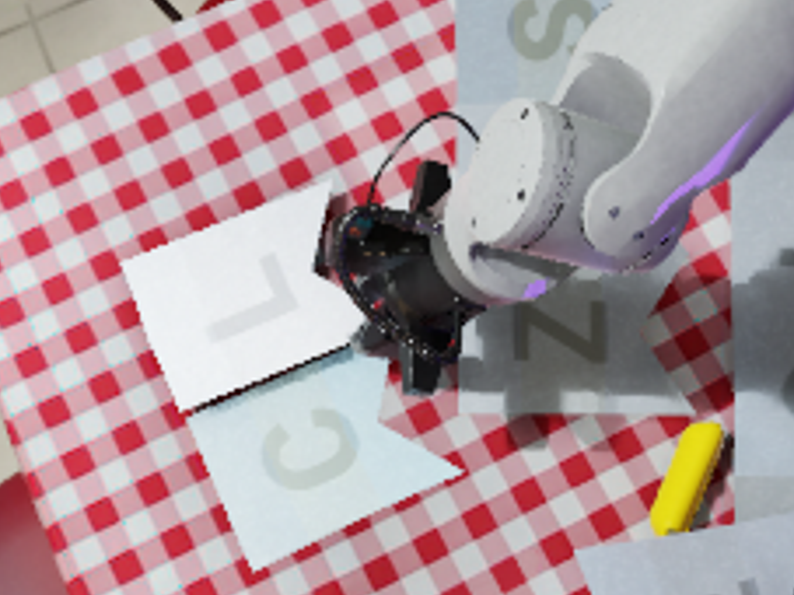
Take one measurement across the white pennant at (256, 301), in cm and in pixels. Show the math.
Physical size ≈ 11.5 cm
Edges: (224, 220), (283, 369)
Size in the image = sqrt((283 - 224)^2 + (369 - 220)^2) = 160 px
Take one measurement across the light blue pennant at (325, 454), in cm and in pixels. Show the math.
Physical size ≈ 11.2 cm
Edges: (287, 374), (356, 520)
Size in the image = sqrt((356 - 287)^2 + (520 - 374)^2) = 161 px
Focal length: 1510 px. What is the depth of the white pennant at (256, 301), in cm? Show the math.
Depth = focal length * physical size / size in the image = 1510 * 11.5 / 160 = 108.5 cm
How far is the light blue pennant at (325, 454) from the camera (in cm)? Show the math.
Depth = focal length * physical size / size in the image = 1510 * 11.2 / 161 = 105.0 cm
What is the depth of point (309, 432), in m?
1.027
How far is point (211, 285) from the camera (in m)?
1.037
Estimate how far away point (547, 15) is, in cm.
109.8
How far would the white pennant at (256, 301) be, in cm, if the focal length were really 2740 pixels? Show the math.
Depth = focal length * physical size / size in the image = 2740 * 11.5 / 160 = 196.9 cm
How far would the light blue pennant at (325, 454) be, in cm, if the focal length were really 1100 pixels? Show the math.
Depth = focal length * physical size / size in the image = 1100 * 11.2 / 161 = 76.5 cm
